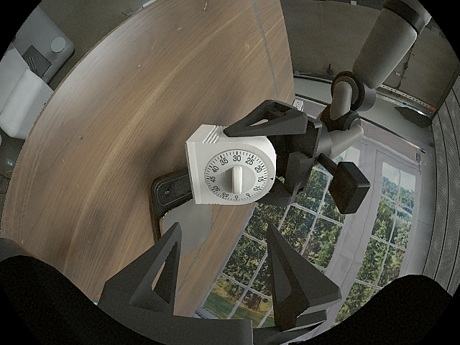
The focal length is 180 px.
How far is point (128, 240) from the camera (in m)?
0.250
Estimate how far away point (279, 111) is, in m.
0.183
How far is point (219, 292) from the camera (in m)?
0.636
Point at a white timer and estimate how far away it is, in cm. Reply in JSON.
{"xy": [218, 181], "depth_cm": 17.3}
